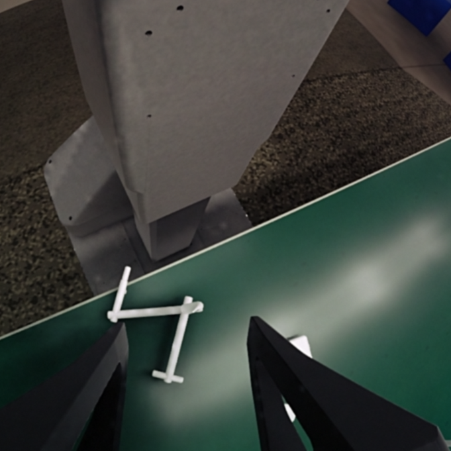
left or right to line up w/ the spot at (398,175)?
Right.
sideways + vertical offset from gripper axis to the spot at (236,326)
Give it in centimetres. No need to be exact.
Right: 3 centimetres; down: 5 centimetres.
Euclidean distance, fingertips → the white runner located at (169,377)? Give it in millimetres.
About 62 millimetres.
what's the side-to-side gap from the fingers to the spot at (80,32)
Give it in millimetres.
Left: 75 millimetres.
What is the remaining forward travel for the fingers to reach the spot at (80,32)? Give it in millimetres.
About 148 millimetres.
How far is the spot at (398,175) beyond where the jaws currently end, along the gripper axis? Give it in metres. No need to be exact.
About 0.14 metres.
